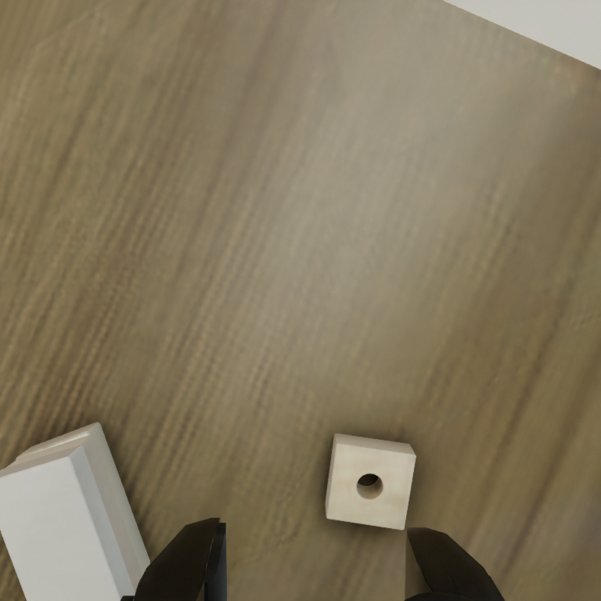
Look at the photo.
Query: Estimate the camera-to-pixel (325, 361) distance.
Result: 10.8 inches.
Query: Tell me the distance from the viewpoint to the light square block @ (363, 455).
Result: 10.3 inches.
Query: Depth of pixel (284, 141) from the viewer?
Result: 10.6 inches.
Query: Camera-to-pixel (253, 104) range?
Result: 10.5 inches.
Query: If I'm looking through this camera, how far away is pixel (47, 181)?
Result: 10.6 inches.
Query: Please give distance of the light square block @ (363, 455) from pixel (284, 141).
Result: 4.8 inches.
